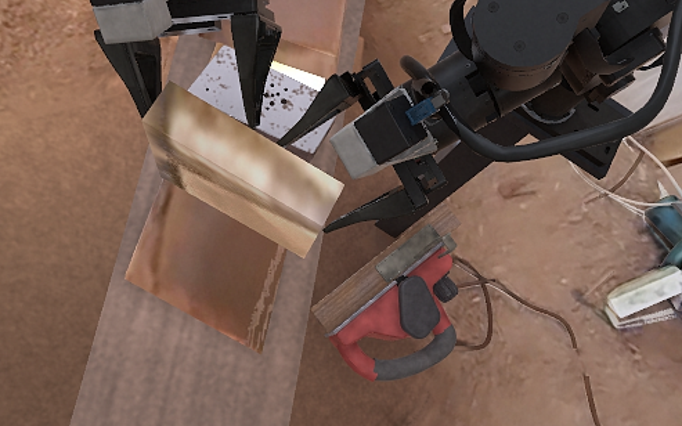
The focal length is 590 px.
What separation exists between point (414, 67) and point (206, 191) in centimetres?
18.6

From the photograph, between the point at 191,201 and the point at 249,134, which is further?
the point at 191,201

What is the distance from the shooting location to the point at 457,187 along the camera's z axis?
34.53 inches

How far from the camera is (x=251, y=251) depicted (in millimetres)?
528

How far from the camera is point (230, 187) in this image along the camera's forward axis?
41.5 centimetres

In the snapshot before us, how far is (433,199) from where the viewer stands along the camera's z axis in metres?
0.950

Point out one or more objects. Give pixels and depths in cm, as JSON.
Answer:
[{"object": "small wooden offcut block", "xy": [303, 192], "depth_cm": 39.7}, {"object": "white power strip", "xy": [664, 281], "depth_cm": 119.3}, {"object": "red hand planer", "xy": [404, 300], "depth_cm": 102.5}]

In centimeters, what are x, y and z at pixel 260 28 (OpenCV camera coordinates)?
(-5.3, -12.2, 39.0)

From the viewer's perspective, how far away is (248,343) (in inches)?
19.90

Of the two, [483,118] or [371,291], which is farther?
[371,291]

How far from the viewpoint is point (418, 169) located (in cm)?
41.0

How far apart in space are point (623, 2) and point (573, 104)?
9.01 inches

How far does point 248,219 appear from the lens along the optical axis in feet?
1.515

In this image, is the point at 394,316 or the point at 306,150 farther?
the point at 394,316

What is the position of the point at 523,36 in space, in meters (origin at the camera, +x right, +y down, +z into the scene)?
(0.102, -0.098, 0.328)

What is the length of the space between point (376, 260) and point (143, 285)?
623 mm

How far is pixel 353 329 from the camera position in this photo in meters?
1.009

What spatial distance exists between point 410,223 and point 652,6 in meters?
0.718
